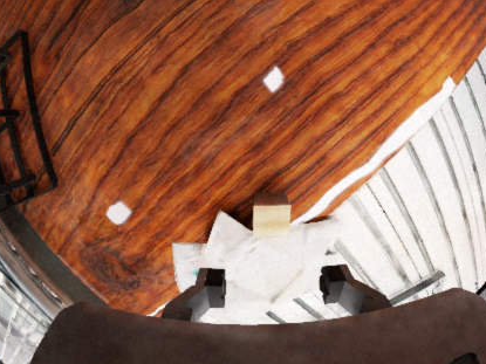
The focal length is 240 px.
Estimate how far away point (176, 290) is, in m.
0.245
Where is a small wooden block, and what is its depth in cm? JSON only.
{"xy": [269, 206], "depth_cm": 18.5}
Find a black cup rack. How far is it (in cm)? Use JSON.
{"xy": [4, 191], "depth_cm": 13.9}
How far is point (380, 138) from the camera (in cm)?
19.9
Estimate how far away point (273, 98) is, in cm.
19.2
